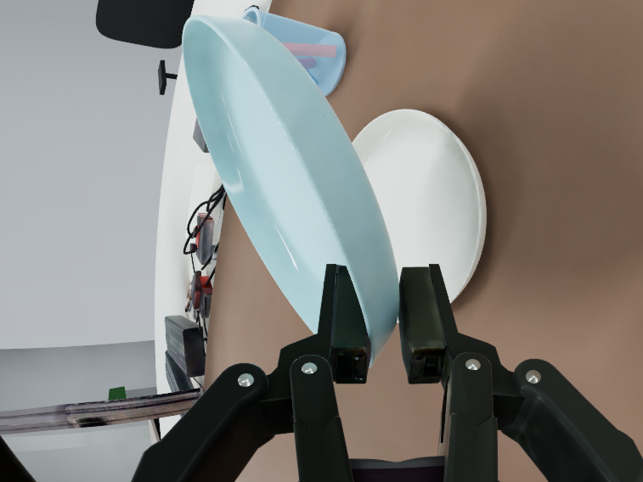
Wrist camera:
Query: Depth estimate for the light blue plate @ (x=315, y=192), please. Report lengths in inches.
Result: The depth of the light blue plate @ (x=315, y=192) is 4.2 in.
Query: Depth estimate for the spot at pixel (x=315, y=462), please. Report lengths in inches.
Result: The depth of the spot at pixel (x=315, y=462) is 3.3 in.
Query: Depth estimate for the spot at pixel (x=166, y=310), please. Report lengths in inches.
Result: The depth of the spot at pixel (x=166, y=310) is 56.4 in.
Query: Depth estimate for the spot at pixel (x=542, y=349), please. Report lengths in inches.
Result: The depth of the spot at pixel (x=542, y=349) is 9.6 in.
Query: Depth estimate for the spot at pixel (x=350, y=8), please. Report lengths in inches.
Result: The depth of the spot at pixel (x=350, y=8) is 16.3 in.
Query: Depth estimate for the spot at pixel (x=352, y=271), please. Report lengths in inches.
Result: The depth of the spot at pixel (x=352, y=271) is 4.5 in.
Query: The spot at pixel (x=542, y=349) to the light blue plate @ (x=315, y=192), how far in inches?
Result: Measured in 3D, the distance from the spot at pixel (x=542, y=349) to the light blue plate @ (x=315, y=192) is 8.9 in.
